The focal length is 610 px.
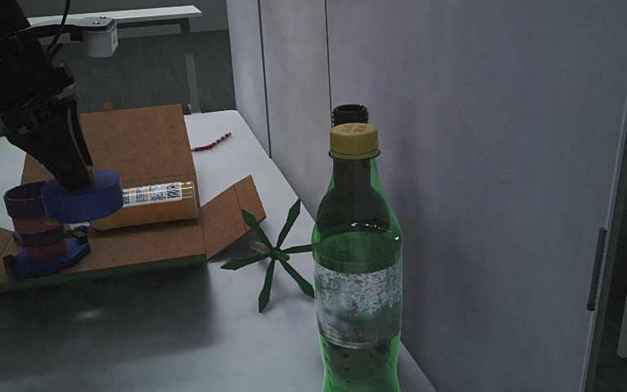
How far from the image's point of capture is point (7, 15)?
0.493m

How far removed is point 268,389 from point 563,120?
0.339 meters

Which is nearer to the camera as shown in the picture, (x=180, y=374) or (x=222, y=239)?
(x=180, y=374)

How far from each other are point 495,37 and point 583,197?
10.9cm

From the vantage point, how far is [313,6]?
2.184 ft

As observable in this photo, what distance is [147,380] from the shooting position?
54.1 cm

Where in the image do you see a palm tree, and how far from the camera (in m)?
(251, 224), 0.630 m

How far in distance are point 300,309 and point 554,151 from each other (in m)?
0.373

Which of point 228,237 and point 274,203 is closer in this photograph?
point 228,237

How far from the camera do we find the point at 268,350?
0.572 meters

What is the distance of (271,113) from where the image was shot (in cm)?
103.3

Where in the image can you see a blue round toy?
[86,208]

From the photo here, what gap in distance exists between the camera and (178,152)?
3.152 feet

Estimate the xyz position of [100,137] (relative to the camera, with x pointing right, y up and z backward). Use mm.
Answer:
(-341, 94, -970)

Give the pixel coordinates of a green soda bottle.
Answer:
[355, 282]

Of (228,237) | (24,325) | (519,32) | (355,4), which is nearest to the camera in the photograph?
(519,32)

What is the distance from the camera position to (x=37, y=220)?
27.81 inches

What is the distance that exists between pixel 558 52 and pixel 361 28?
0.862 ft

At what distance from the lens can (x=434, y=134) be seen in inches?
17.58

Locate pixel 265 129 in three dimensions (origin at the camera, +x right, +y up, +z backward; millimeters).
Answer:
(-87, 121, -1096)
